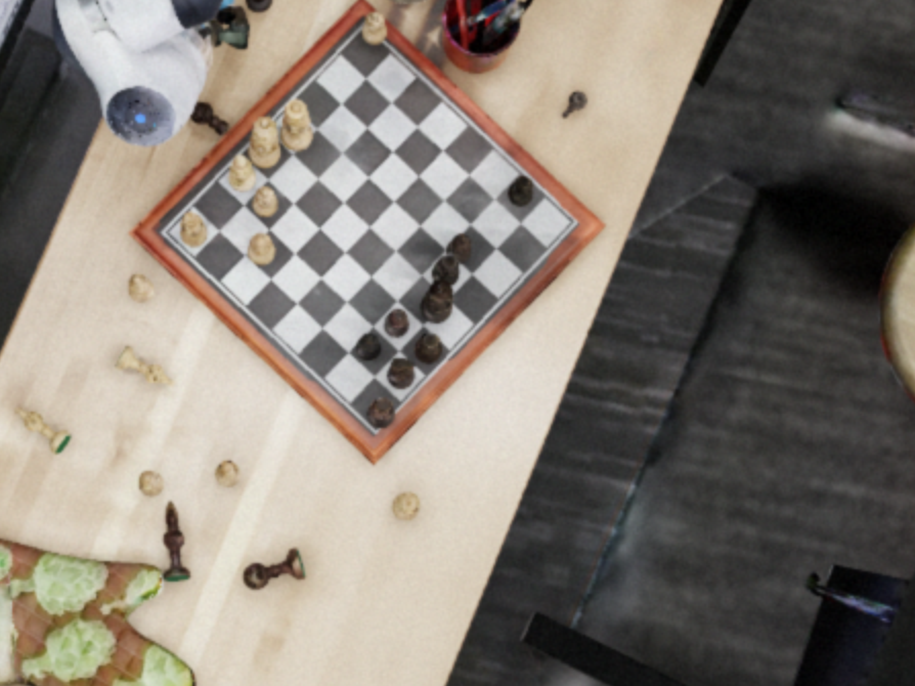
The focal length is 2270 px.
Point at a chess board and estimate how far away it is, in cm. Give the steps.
Pixel: (426, 140)
Edges: (246, 112), (488, 347)
Size in the image = sqrt((488 - 246)^2 + (347 - 112)^2) = 337 px
Actual size: about 37.7 cm
Depth = focal length * actual size / size in the image = 2270 * 37.7 / 337 = 253.9 cm
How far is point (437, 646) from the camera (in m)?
2.505
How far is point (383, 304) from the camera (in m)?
2.518
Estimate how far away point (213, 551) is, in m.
2.508
